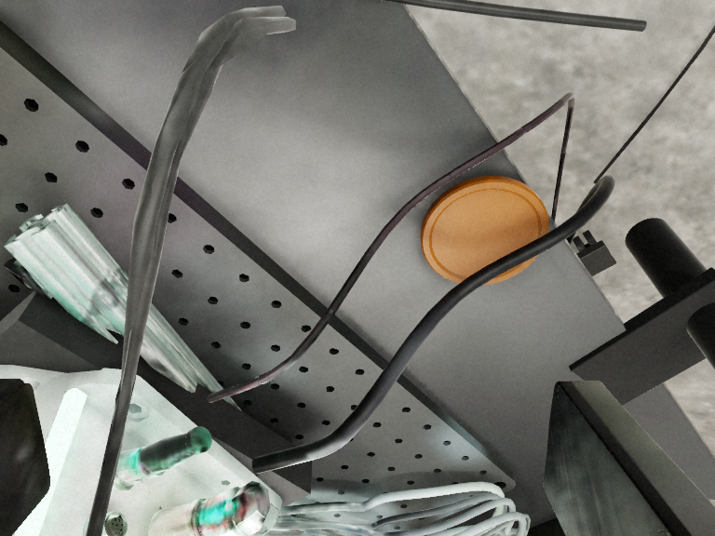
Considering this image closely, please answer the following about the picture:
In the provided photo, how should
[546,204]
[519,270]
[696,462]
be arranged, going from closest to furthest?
[519,270], [696,462], [546,204]

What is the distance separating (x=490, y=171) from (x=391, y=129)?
0.183 feet

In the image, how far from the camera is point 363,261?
24.2cm

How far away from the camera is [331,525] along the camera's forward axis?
406 millimetres

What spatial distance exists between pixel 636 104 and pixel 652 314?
0.98 m

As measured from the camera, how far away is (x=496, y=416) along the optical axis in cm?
39.7

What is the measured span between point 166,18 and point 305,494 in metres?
0.28

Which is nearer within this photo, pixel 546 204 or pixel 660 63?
pixel 660 63

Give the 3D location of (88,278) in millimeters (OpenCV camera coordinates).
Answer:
(-131, 5, 266)

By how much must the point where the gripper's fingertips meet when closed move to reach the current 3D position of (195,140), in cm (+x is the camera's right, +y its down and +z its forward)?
(-6.9, -8.6, 16.1)

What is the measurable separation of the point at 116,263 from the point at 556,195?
0.38 m

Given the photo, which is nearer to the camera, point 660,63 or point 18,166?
point 18,166

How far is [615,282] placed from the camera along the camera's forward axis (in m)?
1.45

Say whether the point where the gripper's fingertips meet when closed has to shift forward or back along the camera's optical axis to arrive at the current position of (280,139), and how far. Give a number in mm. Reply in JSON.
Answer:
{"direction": "forward", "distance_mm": 160}

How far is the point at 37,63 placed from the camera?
23.6cm

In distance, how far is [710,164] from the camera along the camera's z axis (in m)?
1.24

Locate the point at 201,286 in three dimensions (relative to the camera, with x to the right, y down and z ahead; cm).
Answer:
(-8.7, 1.0, 30.3)

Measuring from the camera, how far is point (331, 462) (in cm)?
41.1

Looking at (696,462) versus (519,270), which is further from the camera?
(696,462)

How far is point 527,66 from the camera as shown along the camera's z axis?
1091 millimetres

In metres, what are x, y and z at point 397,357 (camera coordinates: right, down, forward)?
(0.019, 0.043, 0.258)

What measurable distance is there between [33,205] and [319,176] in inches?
5.59

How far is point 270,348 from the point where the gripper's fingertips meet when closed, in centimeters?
23.4

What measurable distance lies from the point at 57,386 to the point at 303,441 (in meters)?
0.18

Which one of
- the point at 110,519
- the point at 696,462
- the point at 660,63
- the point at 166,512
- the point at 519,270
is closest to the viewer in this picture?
the point at 110,519

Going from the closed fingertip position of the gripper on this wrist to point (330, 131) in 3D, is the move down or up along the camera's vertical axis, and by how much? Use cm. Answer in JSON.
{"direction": "up", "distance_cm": 9.0}

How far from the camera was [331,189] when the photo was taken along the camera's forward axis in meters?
0.28
